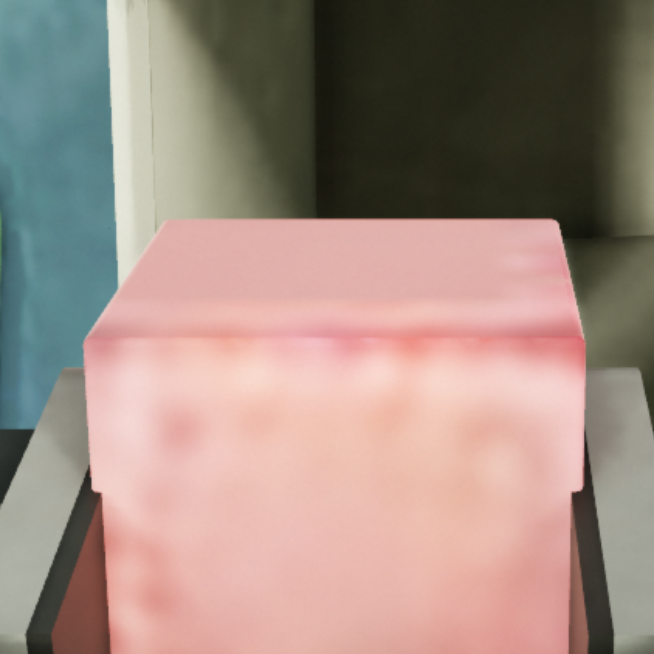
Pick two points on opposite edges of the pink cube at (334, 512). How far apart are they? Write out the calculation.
Real size ≈ 3.3 cm
Opposite edges: (102, 512), (569, 512)
Apparent size = 569 − 102 = 467 px
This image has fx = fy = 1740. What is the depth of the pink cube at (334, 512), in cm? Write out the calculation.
Distance = focal length × real size ÷ apparent size = 1740 × 3.3 ÷ 467 = 12.3 cm
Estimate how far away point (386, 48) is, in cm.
37.5
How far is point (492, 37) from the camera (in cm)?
37.4
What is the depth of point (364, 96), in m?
0.38
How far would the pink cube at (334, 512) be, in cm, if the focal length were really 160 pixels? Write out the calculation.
Distance = focal length × real size ÷ apparent size = 160 × 3.3 ÷ 467 = 1.1 cm
